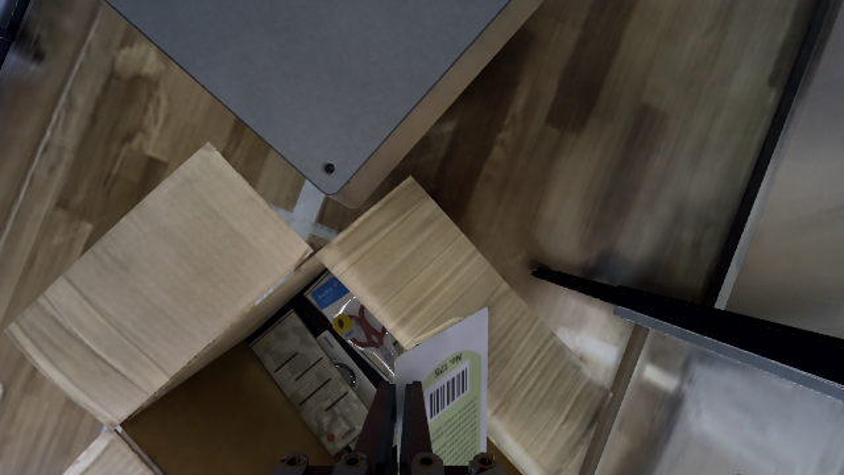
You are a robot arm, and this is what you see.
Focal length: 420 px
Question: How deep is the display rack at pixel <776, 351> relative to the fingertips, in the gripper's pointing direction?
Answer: About 80 mm.

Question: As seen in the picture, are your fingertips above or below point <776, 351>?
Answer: Below.

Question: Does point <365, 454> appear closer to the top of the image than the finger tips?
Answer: No.

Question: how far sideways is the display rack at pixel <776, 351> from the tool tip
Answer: Right by 245 mm.

